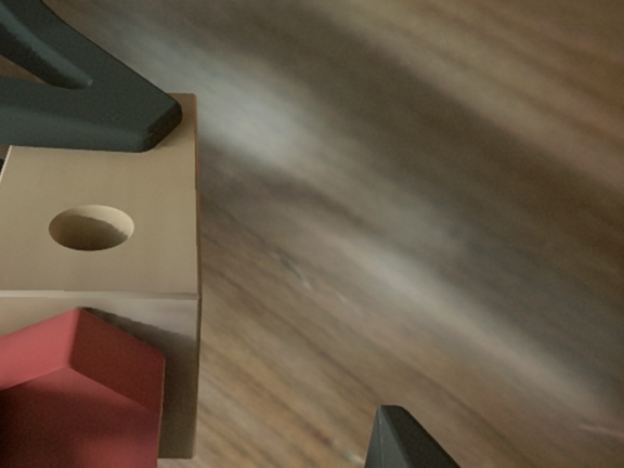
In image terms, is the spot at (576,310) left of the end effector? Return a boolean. False
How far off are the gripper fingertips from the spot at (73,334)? Roughly 1.8 centimetres.
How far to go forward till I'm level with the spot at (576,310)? Roughly 9.6 centimetres.
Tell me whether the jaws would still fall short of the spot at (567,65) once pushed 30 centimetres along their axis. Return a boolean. False
